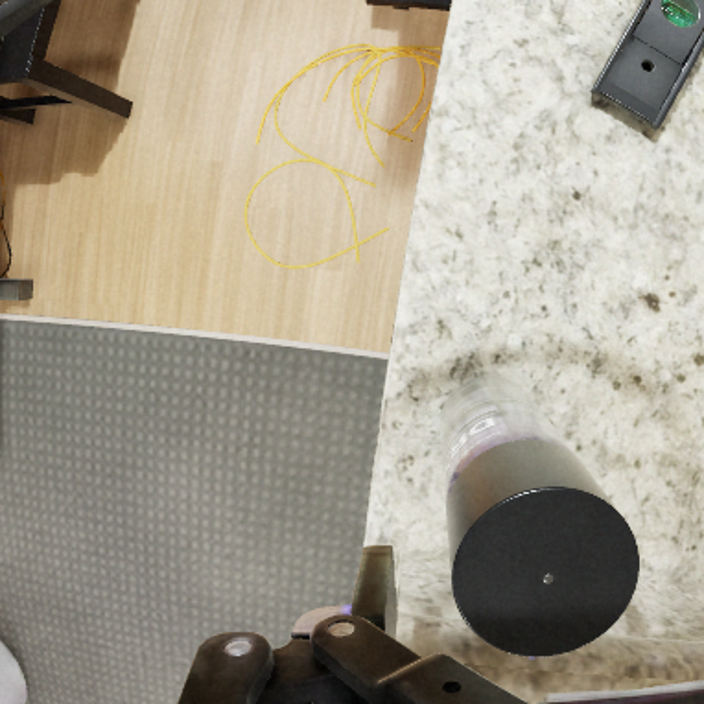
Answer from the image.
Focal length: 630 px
what is distance of pixel (299,91) to the camera
Use cm.
The camera is separated from pixel (299,91) by 114.4 centimeters.
what is distance of pixel (360,644) to the camera
Use cm.
The camera is separated from pixel (360,644) by 10.0 centimeters.
what is distance of pixel (244,43) to the camera
Use cm.
The camera is separated from pixel (244,43) by 114.4 centimeters.
what is distance of pixel (586,135) to the camera
Use cm.
The camera is separated from pixel (586,135) by 29.9 centimeters.
what is distance of pixel (144,80) to the camera
Use cm.
The camera is separated from pixel (144,80) by 117.4 centimeters.
what is distance of pixel (404,496) to the camera
Use cm.
The camera is separated from pixel (404,496) by 33.3 centimeters.
What's the range from the camera to pixel (286,633)? Use cm.
The depth at pixel (286,633) is 128.7 centimeters.
what's the real distance pixel (404,496) to pixel (286,633)
Use cm.
The straight-line distance between pixel (404,496) and pixel (286,633) is 110.5 centimeters.
